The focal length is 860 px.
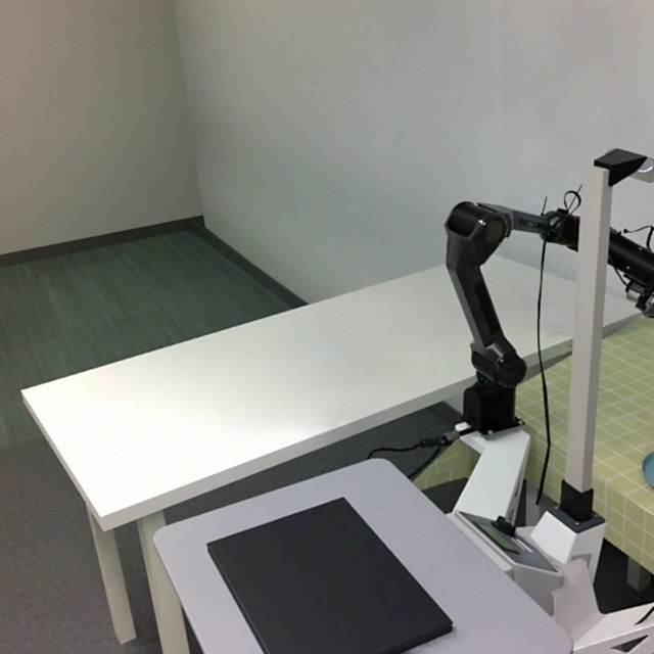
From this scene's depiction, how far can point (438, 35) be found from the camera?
2.683 meters

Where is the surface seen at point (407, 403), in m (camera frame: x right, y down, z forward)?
(0.168, 0.160, 1.799)

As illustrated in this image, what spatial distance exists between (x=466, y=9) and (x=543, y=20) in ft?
1.162

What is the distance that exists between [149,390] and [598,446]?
966mm

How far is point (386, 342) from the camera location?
2.065 meters

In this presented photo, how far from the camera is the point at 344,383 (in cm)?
188.8

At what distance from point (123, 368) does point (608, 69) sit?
1.366m

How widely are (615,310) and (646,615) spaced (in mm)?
1061

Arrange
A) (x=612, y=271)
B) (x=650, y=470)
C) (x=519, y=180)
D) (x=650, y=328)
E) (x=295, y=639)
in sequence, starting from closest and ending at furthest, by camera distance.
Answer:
(x=295, y=639) → (x=650, y=470) → (x=650, y=328) → (x=612, y=271) → (x=519, y=180)

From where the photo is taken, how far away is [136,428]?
1776 mm

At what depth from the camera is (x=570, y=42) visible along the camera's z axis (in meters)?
2.159

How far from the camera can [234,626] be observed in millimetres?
1141

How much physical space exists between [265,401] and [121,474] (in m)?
0.360

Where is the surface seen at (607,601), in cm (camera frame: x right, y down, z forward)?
(73.8, 72.2, 225.8)

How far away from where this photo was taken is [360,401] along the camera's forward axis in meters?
1.811

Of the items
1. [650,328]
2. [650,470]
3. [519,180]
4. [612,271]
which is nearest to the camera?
[650,470]

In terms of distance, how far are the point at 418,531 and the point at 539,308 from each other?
1.645 feet

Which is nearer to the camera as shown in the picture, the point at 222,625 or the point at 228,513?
the point at 222,625

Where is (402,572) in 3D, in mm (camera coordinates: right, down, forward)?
(104, 340, 1186)

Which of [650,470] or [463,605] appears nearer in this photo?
[463,605]

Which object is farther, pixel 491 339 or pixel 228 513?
pixel 491 339

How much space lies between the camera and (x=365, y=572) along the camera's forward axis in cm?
119.2

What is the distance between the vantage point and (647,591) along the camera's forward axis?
7.485 feet
